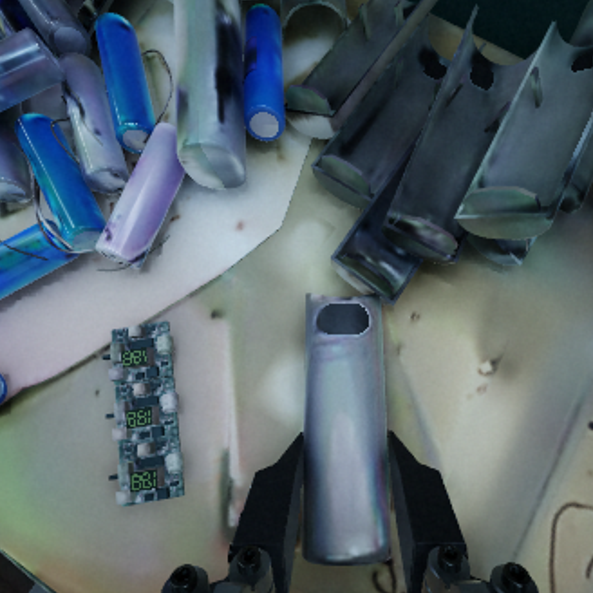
Which is more close to camera, the green circuit board strip seen at (150, 436) or the grey handle cover seen at (351, 505)?
the grey handle cover
What's the z-distance of pixel (301, 402) from the camera (m)?
0.14 m
What's the range from the camera to pixel (590, 385) (m)?
0.13 m
